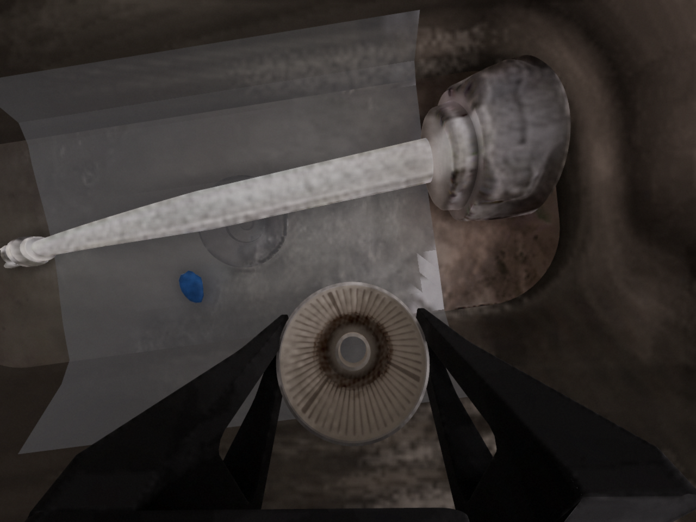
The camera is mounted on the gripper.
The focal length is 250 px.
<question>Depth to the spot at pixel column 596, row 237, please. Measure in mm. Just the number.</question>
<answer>169</answer>
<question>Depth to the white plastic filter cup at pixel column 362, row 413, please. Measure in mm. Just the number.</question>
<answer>109</answer>
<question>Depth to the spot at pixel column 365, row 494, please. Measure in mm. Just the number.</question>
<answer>124</answer>
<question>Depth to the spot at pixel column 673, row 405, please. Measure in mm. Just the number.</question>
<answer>123</answer>
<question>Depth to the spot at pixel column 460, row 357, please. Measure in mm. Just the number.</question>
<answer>71</answer>
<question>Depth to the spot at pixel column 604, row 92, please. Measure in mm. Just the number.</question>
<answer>156</answer>
